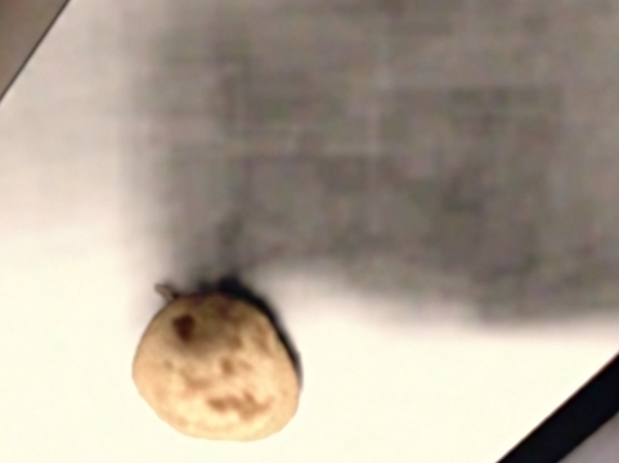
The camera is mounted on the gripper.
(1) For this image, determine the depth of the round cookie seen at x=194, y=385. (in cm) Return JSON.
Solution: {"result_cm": 15.3}
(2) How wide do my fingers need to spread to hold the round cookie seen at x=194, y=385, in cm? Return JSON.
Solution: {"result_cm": 3.8}
